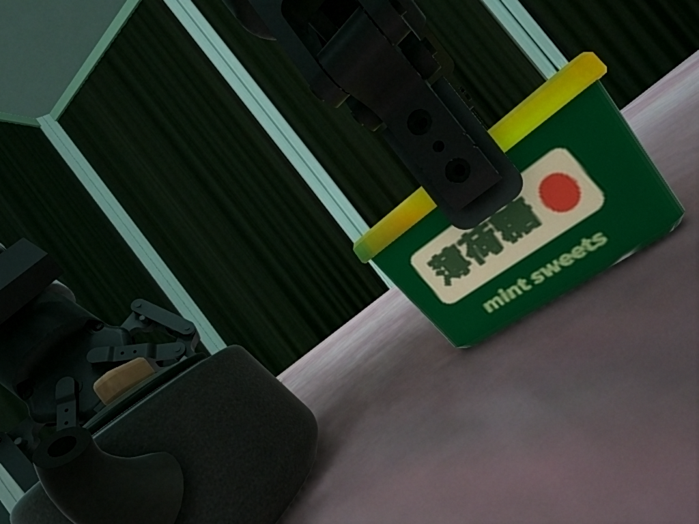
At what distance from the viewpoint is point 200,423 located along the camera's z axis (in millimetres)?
119

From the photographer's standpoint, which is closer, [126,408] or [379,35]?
[379,35]

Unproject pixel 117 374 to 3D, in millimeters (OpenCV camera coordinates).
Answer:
(-83, 40, 143)

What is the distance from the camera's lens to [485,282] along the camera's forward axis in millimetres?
130

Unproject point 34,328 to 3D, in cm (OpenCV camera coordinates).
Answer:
(-23.0, 4.9, 29.5)

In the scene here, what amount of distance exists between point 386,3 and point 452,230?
0.221 feet

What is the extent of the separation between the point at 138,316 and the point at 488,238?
1.032 feet

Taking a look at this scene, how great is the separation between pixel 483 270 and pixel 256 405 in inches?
3.39

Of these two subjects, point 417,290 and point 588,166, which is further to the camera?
point 417,290

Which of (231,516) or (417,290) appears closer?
(231,516)

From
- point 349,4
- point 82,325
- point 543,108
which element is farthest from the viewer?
point 82,325

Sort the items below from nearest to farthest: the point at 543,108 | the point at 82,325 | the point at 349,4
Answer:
the point at 543,108, the point at 349,4, the point at 82,325

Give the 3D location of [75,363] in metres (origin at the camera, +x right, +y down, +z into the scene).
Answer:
(-0.210, 0.078, 0.310)

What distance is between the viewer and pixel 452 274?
133 mm

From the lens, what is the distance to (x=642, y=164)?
0.355 feet

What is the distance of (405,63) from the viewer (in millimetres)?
97

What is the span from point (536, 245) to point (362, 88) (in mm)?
69

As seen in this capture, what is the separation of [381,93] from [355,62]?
0.044 ft

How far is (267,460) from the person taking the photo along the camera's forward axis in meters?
0.122

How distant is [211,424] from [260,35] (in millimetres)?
153

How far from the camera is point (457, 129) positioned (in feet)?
0.334

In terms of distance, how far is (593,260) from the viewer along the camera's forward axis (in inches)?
4.65

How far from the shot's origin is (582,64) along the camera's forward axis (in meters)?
0.104
